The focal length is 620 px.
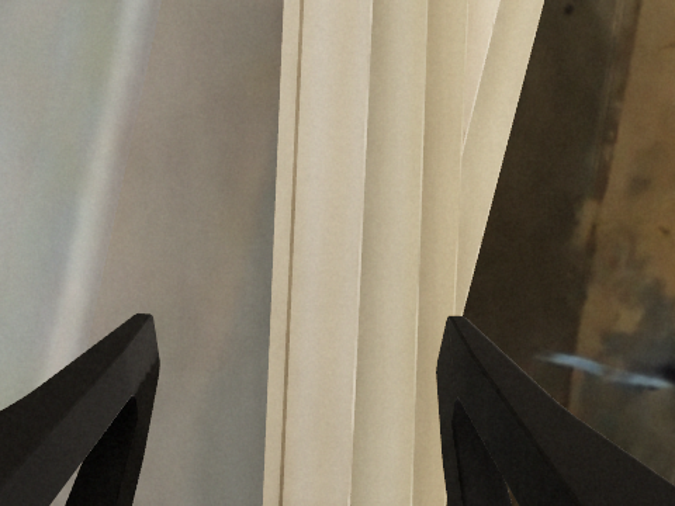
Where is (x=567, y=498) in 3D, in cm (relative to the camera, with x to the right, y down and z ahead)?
(2.2, 2.4, 6.2)

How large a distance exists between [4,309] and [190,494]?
10.9 centimetres

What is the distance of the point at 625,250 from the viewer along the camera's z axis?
3.654 ft

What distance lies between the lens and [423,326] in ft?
0.60

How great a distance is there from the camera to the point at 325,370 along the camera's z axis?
152 mm

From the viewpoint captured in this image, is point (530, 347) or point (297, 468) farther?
point (530, 347)

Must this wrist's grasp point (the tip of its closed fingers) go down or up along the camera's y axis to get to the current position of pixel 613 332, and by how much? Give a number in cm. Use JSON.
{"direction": "down", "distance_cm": 12.5}

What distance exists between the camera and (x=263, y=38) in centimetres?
25.2

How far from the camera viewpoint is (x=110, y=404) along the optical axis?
0.292ft

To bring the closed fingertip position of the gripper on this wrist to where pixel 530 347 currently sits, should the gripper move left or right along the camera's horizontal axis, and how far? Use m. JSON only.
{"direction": "right", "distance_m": 0.350}

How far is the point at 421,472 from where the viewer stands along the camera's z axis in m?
0.18

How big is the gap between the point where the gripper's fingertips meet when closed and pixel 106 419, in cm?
3.8

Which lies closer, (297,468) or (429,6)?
(297,468)

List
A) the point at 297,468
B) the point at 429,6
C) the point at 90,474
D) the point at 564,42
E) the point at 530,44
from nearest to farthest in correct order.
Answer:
1. the point at 90,474
2. the point at 297,468
3. the point at 429,6
4. the point at 530,44
5. the point at 564,42

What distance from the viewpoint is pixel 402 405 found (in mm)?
168

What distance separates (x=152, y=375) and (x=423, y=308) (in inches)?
3.64

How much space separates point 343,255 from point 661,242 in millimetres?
1117

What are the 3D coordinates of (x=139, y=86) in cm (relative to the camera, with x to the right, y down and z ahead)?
(-8.1, -6.9, 25.0)

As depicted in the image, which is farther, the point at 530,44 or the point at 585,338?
the point at 585,338

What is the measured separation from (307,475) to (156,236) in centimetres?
13.5

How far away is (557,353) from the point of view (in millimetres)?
1119

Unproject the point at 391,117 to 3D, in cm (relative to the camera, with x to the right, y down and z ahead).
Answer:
(1.4, -3.6, 16.6)

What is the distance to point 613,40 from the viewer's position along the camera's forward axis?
1097 millimetres

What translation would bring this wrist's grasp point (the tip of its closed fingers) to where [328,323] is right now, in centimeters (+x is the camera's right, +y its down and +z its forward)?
(0.5, 0.1, 3.8)

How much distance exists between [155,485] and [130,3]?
20.0 centimetres

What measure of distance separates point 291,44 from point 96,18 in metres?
0.14

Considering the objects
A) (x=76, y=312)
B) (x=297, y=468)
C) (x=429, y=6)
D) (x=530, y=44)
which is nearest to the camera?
(x=297, y=468)
